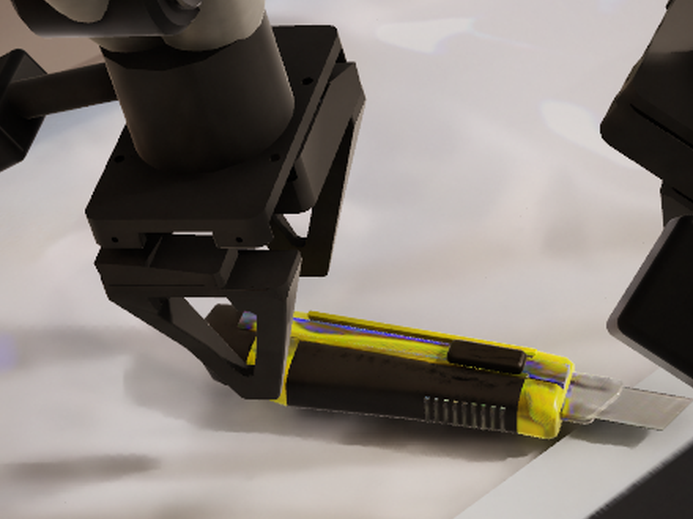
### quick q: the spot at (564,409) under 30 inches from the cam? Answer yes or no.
no

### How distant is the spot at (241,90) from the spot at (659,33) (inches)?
5.8 inches

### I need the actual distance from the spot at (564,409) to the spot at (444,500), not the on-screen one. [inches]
2.1 inches

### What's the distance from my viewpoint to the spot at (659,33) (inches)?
41.6 inches

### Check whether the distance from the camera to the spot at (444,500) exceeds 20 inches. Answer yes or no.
yes

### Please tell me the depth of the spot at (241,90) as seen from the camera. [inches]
44.1 inches

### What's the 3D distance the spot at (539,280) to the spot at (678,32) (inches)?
8.9 inches

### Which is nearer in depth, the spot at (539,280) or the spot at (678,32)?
the spot at (678,32)

